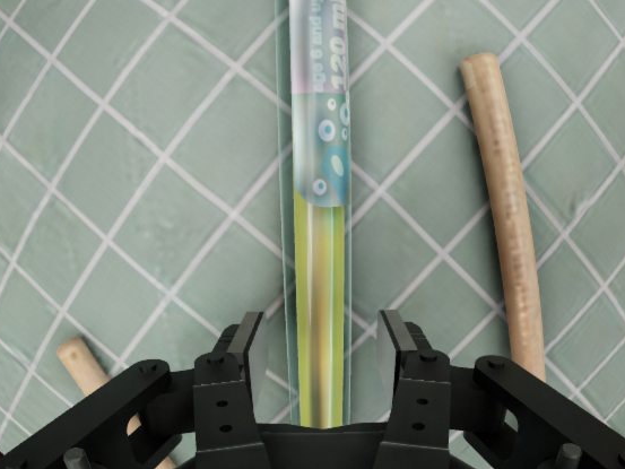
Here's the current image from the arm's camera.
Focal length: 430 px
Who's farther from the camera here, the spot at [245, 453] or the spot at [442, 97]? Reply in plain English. The spot at [442, 97] is deeper.
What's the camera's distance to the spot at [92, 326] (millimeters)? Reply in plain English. Approximately 185 mm.
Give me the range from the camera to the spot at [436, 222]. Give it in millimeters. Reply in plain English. Approximately 174 mm.
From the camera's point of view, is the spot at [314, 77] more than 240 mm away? No.
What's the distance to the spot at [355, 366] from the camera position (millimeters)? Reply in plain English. The depth is 186 mm.
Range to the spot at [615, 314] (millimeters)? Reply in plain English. About 180 mm from the camera.
